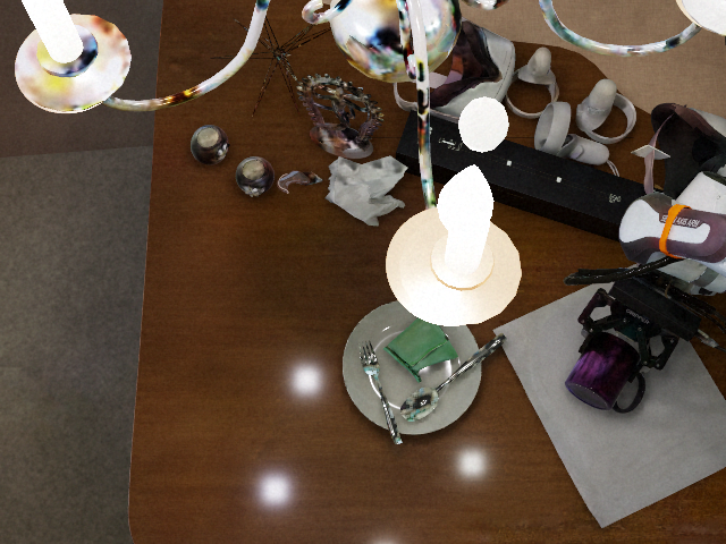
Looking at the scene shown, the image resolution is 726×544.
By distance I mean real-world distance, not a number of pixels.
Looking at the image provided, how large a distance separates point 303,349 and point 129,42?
1.438 metres

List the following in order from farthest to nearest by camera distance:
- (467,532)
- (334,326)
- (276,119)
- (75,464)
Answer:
(75,464)
(276,119)
(334,326)
(467,532)

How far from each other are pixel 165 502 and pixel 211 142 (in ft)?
1.940

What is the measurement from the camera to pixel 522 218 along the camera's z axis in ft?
6.110

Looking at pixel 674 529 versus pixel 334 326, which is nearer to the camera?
pixel 674 529

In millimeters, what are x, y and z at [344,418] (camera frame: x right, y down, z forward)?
(-29, 231, 1746)

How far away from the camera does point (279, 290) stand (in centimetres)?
181.8

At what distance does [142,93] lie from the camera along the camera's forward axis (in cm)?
286.0

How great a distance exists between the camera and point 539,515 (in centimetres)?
169.6

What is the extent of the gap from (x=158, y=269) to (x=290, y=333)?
0.813ft

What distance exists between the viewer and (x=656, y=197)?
4.849ft

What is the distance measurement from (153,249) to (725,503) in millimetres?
996

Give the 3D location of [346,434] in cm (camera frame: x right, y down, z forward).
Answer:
(-2.6, 25.5, 173.8)

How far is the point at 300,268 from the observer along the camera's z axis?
1.832 meters

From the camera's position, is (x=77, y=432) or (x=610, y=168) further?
(x=77, y=432)

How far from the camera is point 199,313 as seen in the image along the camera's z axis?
1805 millimetres

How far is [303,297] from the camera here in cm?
181.4
